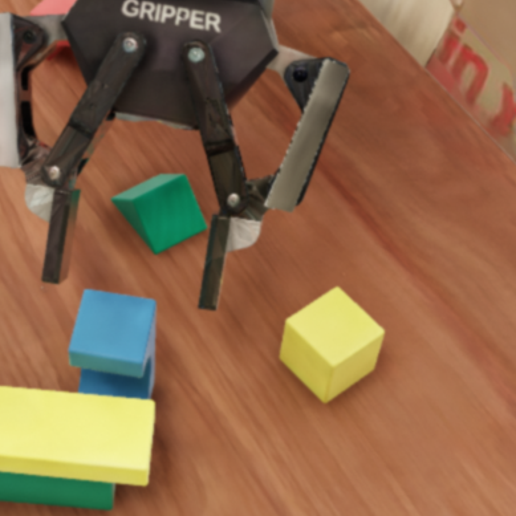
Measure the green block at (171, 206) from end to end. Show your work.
Actual size ≈ 3.2 cm
Endpoints: (132, 226), (194, 195)
Apparent size = √((194 - 132)² + (226 - 195)²) = 69 px
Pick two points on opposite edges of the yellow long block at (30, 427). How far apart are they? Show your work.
Actual size ≈ 3.2 cm
Endpoints: (26, 473), (35, 388)
Apparent size = √((35 - 26)² + (473 - 388)²) = 85 px
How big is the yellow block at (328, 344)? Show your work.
Actual size ≈ 4.0 cm
Endpoints: (297, 376), (363, 311)
Apparent size = √((363 - 297)² + (376 - 311)²) = 93 px
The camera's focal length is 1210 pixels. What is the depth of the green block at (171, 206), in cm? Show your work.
Distance = focal length × actual size / apparent size = 1210 × 3.2 / 69 = 56.1 cm
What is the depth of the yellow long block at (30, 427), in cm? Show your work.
Distance = focal length × actual size / apparent size = 1210 × 3.2 / 85 = 45.6 cm
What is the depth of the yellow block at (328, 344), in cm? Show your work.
Distance = focal length × actual size / apparent size = 1210 × 4.0 / 93 = 52.0 cm
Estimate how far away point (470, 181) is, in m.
0.579
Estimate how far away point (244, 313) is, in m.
0.535
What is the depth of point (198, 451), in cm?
49.3
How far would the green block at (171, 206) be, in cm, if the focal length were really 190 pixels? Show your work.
Distance = focal length × actual size / apparent size = 190 × 3.2 / 69 = 8.8 cm
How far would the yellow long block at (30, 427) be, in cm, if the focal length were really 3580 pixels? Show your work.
Distance = focal length × actual size / apparent size = 3580 × 3.2 / 85 = 134.8 cm
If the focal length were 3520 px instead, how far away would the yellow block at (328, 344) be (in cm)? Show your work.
Distance = focal length × actual size / apparent size = 3520 × 4.0 / 93 = 151.4 cm
